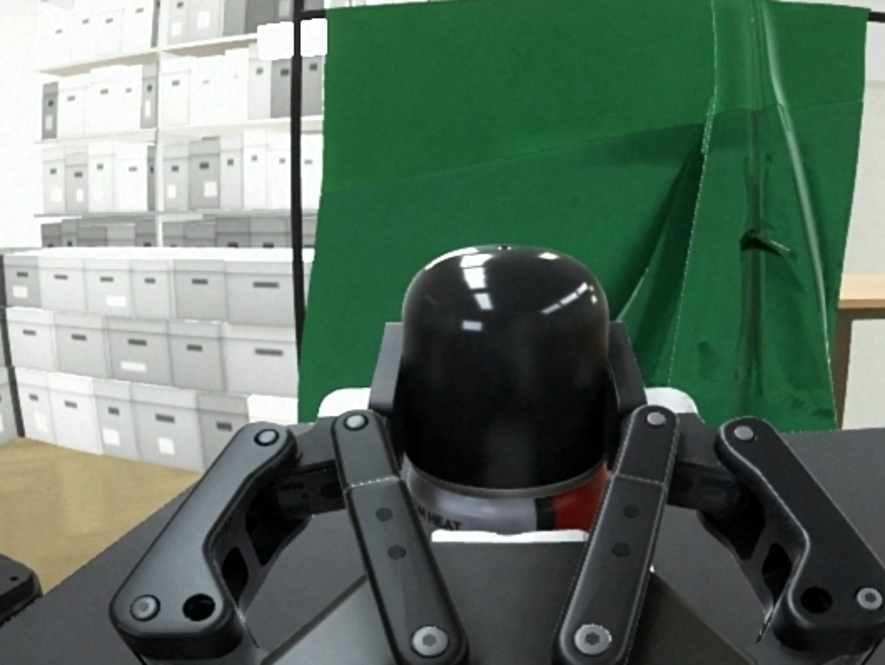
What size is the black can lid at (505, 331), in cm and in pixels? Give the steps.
Actual span ≈ 5.7 cm
Opposite edges: (505, 243), (505, 489)
Span in pixels = 489 − 243 = 246 px
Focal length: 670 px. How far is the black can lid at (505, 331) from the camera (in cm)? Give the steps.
Depth = focal length × actual span / span in pixels = 670 × 5.7 / 246 = 15.5 cm
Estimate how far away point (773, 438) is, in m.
0.131
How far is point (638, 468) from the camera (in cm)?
12.6
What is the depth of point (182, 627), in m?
0.089
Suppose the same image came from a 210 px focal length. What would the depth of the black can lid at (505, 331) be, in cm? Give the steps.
Depth = focal length × actual span / span in pixels = 210 × 5.7 / 246 = 4.9 cm
